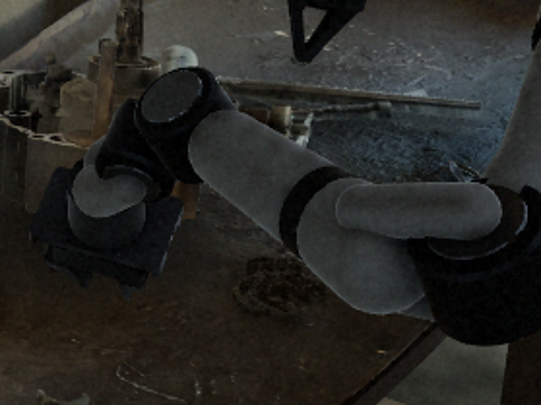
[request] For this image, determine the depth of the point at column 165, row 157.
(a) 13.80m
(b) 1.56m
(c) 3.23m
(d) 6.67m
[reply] (b) 1.56m
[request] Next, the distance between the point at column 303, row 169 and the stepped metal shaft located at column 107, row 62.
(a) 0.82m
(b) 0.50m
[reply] (b) 0.50m
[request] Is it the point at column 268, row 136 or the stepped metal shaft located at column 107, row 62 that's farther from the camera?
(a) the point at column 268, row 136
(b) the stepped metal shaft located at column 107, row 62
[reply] (b) the stepped metal shaft located at column 107, row 62
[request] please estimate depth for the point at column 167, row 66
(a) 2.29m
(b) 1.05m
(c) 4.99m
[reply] (a) 2.29m
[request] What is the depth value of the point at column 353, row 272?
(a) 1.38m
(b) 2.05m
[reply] (a) 1.38m
